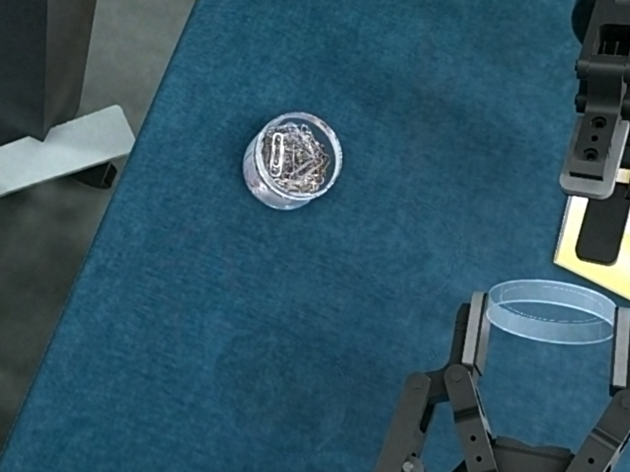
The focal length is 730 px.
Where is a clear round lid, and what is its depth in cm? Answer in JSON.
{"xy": [533, 318], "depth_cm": 37.9}
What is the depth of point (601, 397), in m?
0.558
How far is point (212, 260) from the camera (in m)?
0.481
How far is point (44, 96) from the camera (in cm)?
81.0
